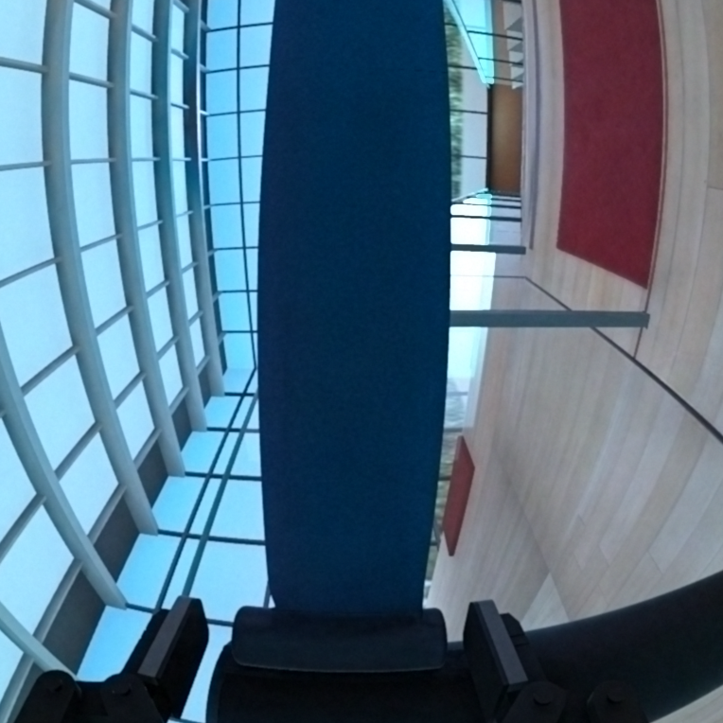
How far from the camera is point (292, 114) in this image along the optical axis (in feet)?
0.299

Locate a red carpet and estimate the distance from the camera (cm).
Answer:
[610, 106], 100.0 cm

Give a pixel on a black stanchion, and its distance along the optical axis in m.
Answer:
(325, 509), 0.108 m

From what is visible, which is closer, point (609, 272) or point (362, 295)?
point (362, 295)

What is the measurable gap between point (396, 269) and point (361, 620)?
0.349ft

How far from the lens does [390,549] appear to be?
4.40 inches

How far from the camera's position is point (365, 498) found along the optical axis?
108mm

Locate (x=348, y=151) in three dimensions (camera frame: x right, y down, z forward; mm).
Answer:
(-3, -52, 93)

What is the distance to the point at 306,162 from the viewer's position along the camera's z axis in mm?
94

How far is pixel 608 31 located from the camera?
0.876 m

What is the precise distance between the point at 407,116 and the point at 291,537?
11.7cm

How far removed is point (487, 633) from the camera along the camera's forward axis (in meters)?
0.097

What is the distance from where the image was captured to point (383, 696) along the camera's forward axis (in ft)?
0.350

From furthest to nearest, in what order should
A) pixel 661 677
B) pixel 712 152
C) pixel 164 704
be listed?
pixel 712 152, pixel 661 677, pixel 164 704

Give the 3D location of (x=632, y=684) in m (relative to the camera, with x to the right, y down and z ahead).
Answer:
(0.101, 0.122, 0.098)

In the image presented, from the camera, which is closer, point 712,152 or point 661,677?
point 661,677

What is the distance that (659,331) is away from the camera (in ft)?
3.125

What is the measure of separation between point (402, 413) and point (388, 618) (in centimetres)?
7.0

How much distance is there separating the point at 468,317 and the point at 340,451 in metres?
0.924
